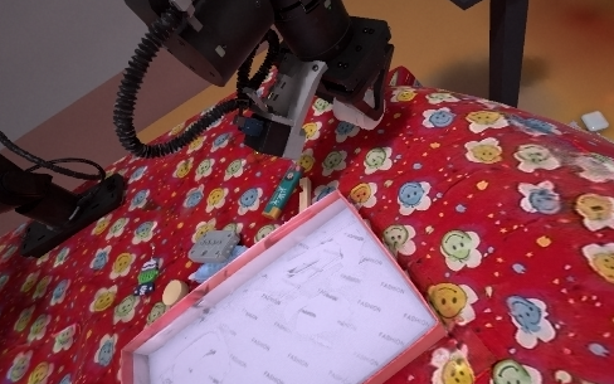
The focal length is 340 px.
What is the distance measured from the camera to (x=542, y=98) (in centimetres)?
87.7

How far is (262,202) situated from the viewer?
18.13 inches

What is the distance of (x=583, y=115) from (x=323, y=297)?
34.21 inches

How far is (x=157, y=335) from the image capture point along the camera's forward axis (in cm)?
38.8

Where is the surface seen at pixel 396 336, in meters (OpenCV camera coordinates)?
(0.078, 0.124, 0.284)

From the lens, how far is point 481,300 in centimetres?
27.1

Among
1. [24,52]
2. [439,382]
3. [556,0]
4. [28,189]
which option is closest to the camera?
[439,382]

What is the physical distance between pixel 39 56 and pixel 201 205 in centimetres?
177.2

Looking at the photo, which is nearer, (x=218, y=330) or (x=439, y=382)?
(x=439, y=382)

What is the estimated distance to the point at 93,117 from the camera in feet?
5.837

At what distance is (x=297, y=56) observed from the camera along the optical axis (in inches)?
11.62

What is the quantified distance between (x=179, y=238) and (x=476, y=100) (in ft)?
1.443

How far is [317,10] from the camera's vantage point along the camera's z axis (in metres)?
0.254

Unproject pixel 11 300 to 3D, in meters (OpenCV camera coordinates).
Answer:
(-0.475, 0.177, 0.602)

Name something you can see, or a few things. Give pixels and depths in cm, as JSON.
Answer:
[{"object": "cartoon keychain", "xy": [146, 278], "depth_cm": 46.5}, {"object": "grey plastic block", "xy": [220, 242], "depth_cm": 41.9}]

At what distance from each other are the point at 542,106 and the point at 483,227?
785 millimetres

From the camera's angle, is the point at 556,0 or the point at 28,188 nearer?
the point at 28,188

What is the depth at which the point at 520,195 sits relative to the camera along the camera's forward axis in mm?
301
